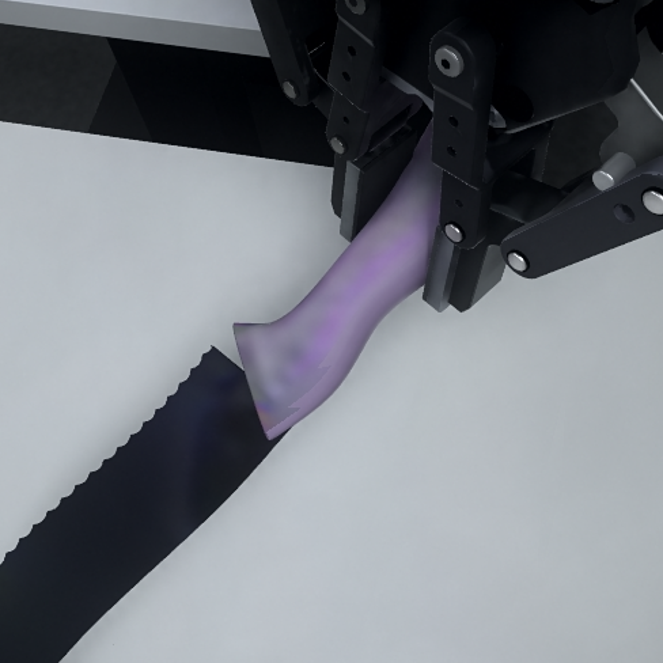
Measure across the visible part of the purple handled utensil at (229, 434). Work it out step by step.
True span ≈ 3.5 cm
Opposite edges: (179, 384), (259, 463)
Span in pixels = √((259 - 179)² + (463 - 384)²) = 112 px
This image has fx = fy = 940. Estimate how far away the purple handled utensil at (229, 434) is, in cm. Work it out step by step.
Depth = focal length · true span / span in pixels = 940 · 3.5 / 112 = 29.4 cm
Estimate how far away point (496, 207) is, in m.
0.23
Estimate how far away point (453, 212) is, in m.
0.23
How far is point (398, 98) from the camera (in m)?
0.24
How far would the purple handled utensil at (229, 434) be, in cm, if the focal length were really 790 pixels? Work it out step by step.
Depth = focal length · true span / span in pixels = 790 · 3.5 / 112 = 24.7 cm
